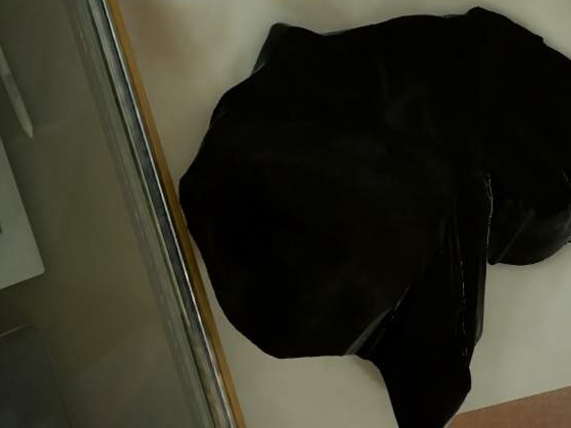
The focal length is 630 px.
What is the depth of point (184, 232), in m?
0.578
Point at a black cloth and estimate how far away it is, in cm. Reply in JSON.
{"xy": [323, 181], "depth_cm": 52.6}
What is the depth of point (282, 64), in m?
0.587
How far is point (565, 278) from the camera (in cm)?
64.2
